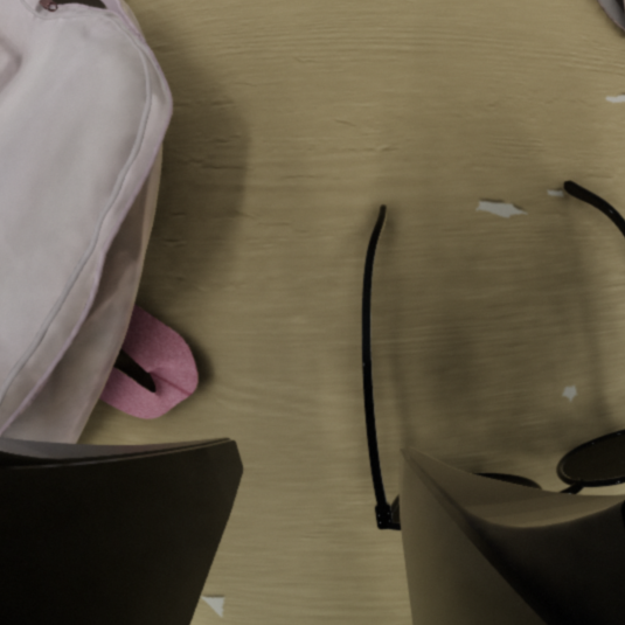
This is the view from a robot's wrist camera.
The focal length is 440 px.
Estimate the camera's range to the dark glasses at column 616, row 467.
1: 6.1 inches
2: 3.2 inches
1
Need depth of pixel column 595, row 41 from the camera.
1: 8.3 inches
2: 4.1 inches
1
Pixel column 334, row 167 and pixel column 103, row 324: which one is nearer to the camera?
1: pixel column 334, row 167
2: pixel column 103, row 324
2
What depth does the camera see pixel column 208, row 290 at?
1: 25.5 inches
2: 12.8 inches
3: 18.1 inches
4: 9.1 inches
4
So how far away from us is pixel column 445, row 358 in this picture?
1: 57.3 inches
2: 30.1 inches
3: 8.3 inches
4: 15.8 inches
3
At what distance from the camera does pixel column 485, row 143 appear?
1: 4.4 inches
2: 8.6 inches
2
